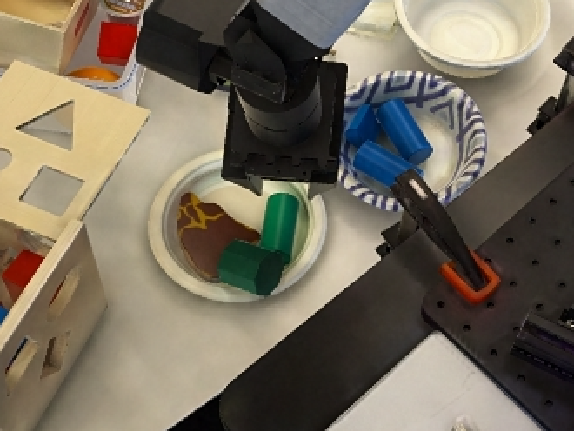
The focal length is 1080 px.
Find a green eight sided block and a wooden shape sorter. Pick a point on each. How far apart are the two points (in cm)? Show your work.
Green eight sided block: at (256, 266), depth ≈ 88.4 cm
Wooden shape sorter: at (18, 101), depth ≈ 85.5 cm
Offset in the image plane ≈ 22.7 cm
Depth offset = 88.4 − 85.5 = 2.9 cm
Straight-line distance = √(offset in the image plane² + depth offset²) = √(22.7² + 2.9²) = 22.9 cm
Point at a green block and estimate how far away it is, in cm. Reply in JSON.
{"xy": [277, 214], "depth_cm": 94.0}
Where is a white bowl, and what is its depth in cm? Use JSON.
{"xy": [507, 23], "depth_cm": 112.1}
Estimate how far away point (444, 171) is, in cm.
101.3
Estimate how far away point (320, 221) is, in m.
0.95
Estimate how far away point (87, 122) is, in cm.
85.2
